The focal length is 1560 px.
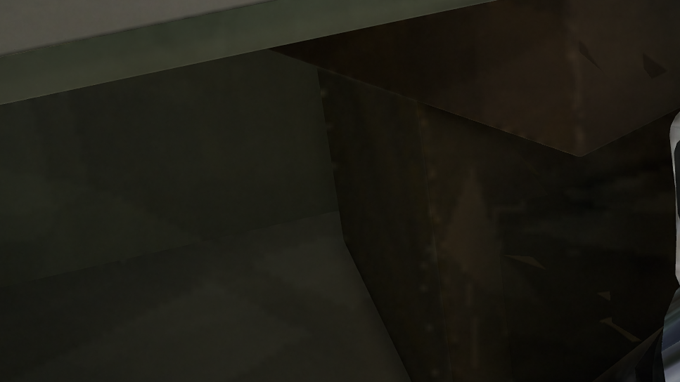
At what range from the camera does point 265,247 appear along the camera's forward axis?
2.902 feet

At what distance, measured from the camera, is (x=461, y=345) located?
0.615 metres

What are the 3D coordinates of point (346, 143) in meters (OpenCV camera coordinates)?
(0.003, -0.024, 0.779)

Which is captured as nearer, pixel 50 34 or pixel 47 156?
pixel 50 34

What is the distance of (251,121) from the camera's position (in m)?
0.881

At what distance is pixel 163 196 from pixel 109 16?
528 mm

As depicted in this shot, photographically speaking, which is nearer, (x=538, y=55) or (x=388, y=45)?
(x=538, y=55)

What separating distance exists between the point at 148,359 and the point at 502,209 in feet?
0.868

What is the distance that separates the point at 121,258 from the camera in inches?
35.27

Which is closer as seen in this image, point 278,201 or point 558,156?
point 558,156

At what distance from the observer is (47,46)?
363mm

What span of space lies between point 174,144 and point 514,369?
12.39 inches

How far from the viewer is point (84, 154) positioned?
865mm

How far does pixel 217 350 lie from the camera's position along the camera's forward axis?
31.05 inches

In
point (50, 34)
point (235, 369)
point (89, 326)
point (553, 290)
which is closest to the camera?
point (50, 34)

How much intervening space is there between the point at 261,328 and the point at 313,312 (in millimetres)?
29

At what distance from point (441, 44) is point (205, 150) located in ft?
1.173

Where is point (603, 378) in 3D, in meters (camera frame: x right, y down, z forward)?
(0.077, 0.055, 0.457)

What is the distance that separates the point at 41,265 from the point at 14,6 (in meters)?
0.544

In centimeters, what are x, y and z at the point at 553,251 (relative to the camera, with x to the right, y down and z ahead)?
(8.3, 2.3, 60.6)

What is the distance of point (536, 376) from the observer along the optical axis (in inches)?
24.73

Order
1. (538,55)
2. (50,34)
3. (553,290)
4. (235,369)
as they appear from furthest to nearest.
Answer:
(235,369)
(553,290)
(538,55)
(50,34)

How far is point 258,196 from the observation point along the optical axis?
900 millimetres
